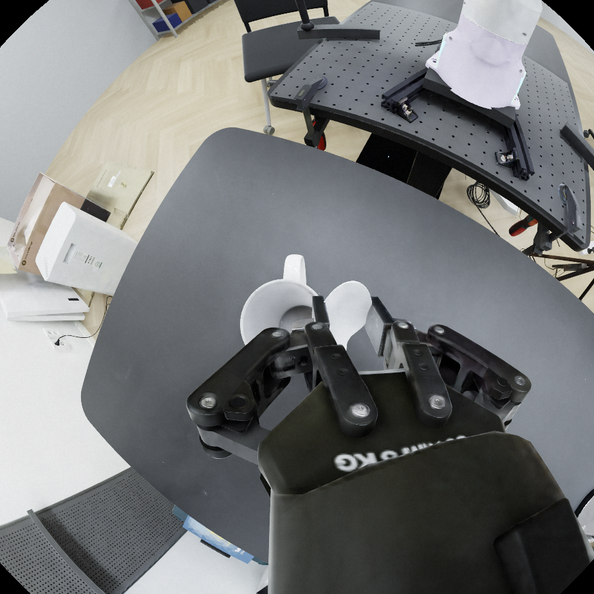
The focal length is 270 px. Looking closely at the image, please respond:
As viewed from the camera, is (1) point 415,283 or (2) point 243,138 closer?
(1) point 415,283

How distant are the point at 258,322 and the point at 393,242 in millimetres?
226

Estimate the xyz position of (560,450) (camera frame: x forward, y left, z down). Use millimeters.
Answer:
(259, -477, 271)

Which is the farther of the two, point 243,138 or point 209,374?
point 243,138

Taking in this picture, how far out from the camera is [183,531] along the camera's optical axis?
59.9 cm

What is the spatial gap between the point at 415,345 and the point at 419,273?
29.2 cm

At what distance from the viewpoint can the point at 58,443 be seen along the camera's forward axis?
57.4 cm

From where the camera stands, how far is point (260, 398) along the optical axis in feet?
0.34

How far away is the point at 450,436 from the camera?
65 mm

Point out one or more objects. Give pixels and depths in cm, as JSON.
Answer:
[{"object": "white rounded box", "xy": [92, 252], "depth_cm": 104.4}]

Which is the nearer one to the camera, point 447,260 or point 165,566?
point 447,260

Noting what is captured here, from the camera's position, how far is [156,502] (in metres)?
0.65

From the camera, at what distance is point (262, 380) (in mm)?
105

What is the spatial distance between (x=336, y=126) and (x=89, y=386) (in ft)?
5.04

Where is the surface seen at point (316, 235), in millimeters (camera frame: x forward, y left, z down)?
(393, -29, -92)

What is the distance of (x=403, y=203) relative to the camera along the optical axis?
0.38 meters

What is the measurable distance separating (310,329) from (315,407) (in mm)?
46

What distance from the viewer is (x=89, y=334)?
1.32 m
